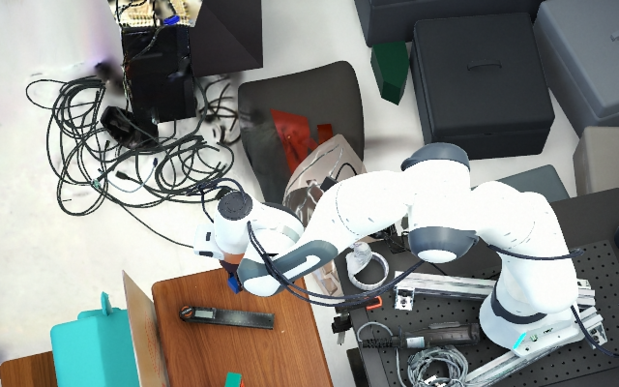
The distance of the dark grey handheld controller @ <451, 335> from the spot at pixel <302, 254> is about 0.58 m.
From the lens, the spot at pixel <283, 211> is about 2.27 m away.
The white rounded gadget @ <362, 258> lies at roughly 2.61 m from the camera.
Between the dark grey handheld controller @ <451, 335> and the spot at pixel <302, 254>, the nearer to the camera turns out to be the spot at pixel <302, 254>.
